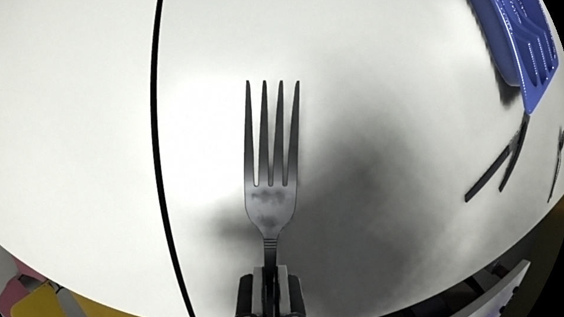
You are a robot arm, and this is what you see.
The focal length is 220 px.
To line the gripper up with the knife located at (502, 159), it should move 11.0 inches right and 2.1 inches up.
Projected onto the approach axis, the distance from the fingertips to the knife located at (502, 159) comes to 1.7 inches.
